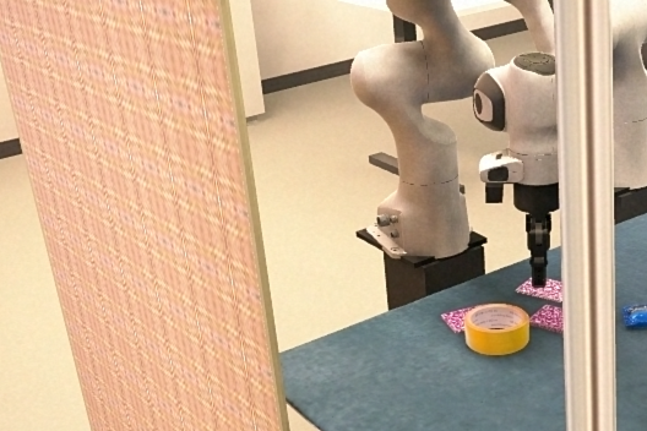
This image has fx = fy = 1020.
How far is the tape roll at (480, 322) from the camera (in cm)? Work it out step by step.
True size ~ 9.9 cm
Edge pixels: (464, 329), (529, 329)
Size in pixels = 529 - 464 = 65 px
Distance from the camera = focal length * true size / size in pixels = 1020 * 9.9 / 65 = 155.4 cm
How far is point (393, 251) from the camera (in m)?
1.92
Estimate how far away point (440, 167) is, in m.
1.84
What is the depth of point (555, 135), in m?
1.47
